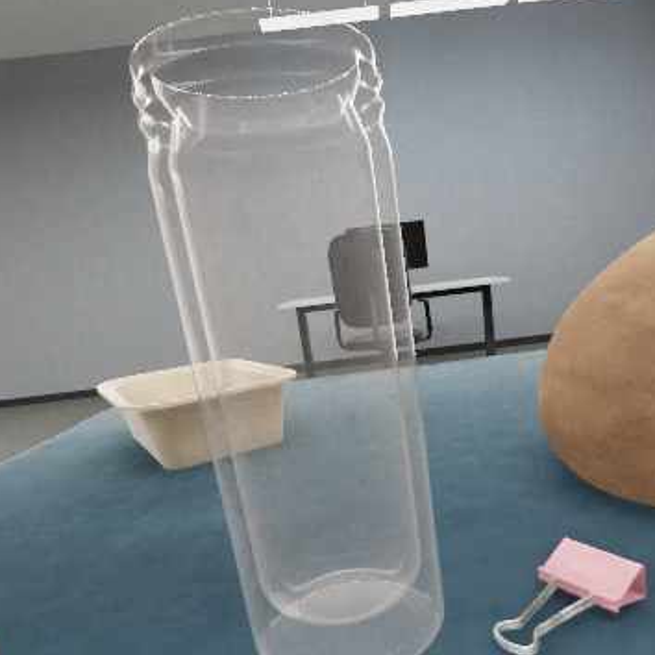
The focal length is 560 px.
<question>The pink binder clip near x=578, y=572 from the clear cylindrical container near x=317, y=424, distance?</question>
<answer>4.4 inches</answer>
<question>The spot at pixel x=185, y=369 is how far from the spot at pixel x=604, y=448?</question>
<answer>16.4 inches</answer>
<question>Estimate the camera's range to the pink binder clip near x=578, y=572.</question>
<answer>6.9 inches</answer>
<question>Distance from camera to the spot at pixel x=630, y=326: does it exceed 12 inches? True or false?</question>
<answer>false</answer>
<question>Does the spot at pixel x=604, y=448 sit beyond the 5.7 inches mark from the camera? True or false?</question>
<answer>true</answer>
